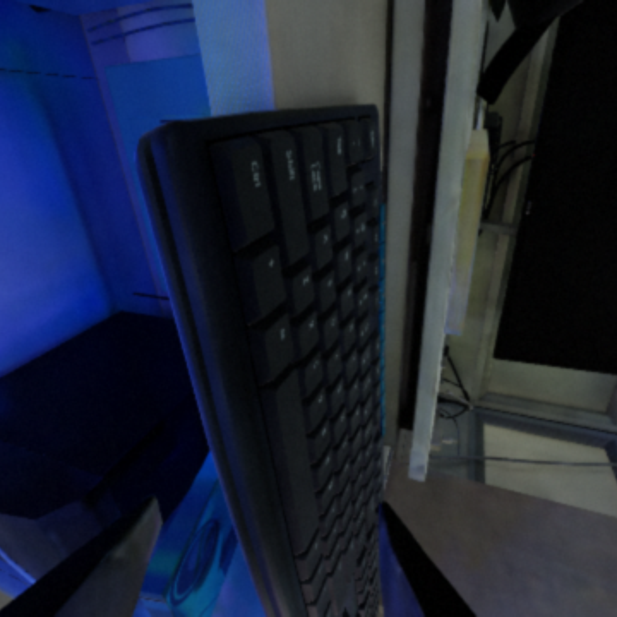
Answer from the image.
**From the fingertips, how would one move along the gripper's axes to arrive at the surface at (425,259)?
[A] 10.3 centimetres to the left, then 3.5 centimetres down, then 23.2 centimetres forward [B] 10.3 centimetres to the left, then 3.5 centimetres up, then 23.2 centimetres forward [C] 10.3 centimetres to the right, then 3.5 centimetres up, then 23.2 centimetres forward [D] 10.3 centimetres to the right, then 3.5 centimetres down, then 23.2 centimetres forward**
[C]

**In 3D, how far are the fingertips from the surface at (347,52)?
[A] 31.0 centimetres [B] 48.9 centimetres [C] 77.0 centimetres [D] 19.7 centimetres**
[D]

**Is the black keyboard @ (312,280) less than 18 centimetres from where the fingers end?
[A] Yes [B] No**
[A]

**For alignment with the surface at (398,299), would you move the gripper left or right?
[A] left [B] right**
[B]

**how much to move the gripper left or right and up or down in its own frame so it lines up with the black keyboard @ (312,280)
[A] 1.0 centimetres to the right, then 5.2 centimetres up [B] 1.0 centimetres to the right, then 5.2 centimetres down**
[A]

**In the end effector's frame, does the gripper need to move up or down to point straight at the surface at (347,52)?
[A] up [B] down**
[A]

